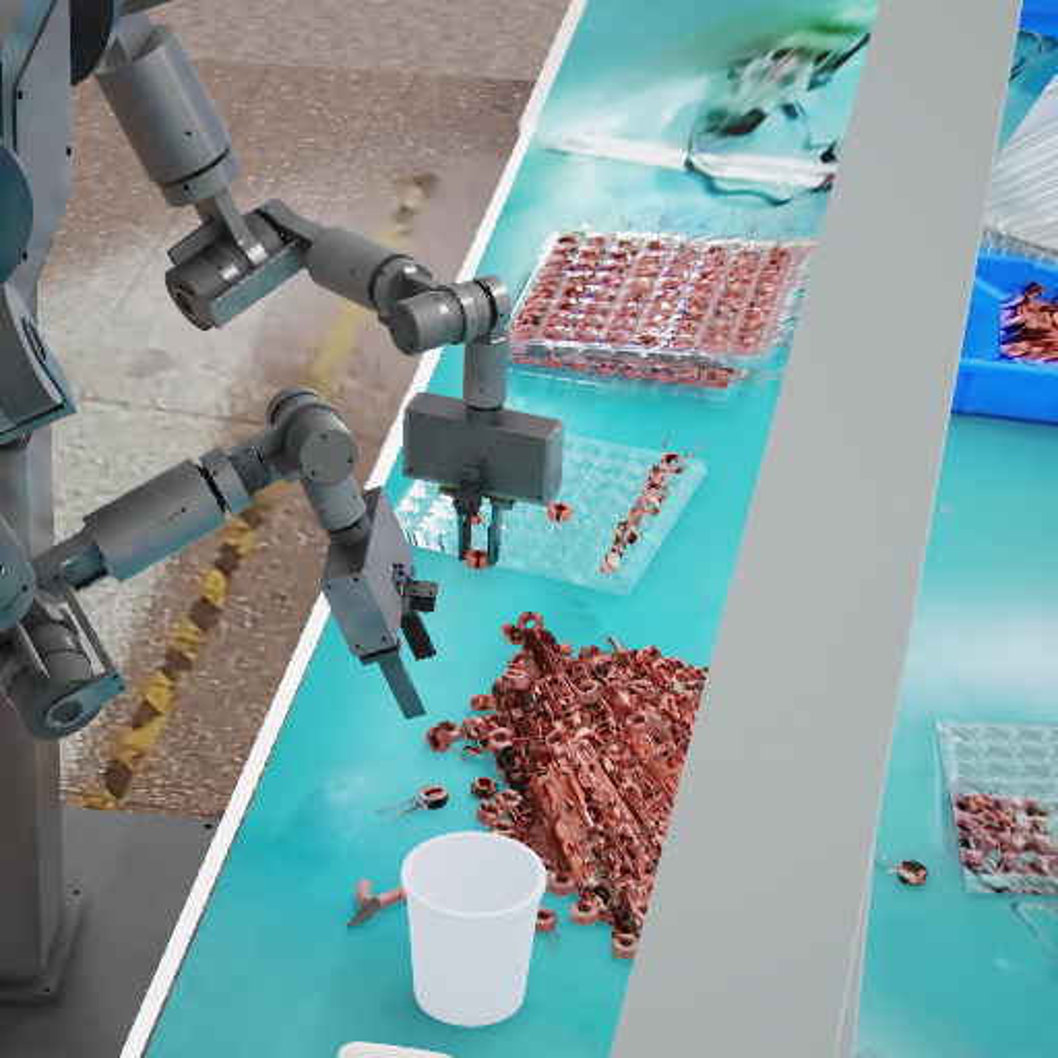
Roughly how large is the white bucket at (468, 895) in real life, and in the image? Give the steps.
Real size ≈ 17.5 cm
Edge pixels: (473, 833), (473, 1027)
Size in the image = 1027 - 833 = 194 px
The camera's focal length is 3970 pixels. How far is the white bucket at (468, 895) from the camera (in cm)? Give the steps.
Depth = focal length · real size / size in the image = 3970 · 17.5 / 194 = 358.1 cm
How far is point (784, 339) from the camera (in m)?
4.66
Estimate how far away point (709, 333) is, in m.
4.64
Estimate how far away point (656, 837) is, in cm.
378.1
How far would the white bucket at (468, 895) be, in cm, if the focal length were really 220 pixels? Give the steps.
Depth = focal length · real size / size in the image = 220 · 17.5 / 194 = 19.8 cm
